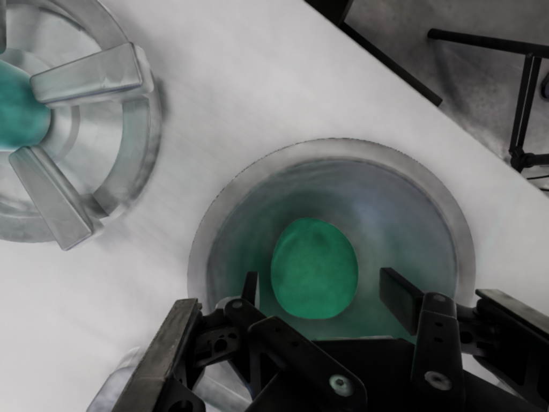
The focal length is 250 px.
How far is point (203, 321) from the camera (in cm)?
10.6
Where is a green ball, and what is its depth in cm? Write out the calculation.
Position in the image: (320, 263)
Edges: (314, 217), (314, 319)
Size in the image = 319 − 217 = 102 px
True size ≈ 6.5 cm
Distance from the camera = focal length × true size ÷ size in the image = 250 × 6.5 ÷ 102 = 15.9 cm
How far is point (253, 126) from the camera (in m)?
0.131
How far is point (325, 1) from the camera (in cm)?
39.6
